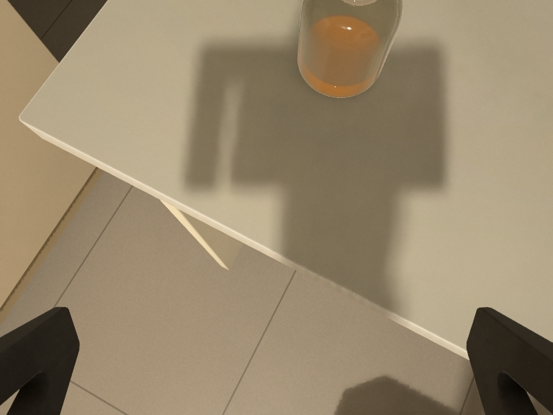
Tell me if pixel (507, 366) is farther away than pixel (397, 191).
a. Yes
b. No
b
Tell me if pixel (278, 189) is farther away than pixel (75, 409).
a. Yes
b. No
b
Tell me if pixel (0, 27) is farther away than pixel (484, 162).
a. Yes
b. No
a
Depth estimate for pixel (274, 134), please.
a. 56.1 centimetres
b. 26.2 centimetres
b
